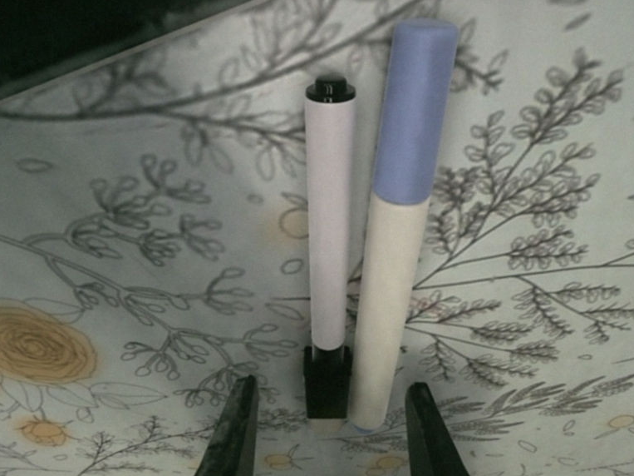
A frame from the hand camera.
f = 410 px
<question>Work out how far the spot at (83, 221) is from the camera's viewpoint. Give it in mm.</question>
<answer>about 97 millimetres</answer>
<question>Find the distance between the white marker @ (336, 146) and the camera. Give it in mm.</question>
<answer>about 75 millimetres</answer>
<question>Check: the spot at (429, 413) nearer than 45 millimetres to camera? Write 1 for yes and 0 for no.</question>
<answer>0</answer>
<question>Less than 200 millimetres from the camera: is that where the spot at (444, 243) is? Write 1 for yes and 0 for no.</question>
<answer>1</answer>
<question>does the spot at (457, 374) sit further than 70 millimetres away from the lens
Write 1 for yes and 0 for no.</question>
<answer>1</answer>
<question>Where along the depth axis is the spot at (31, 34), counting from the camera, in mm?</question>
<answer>about 83 millimetres</answer>
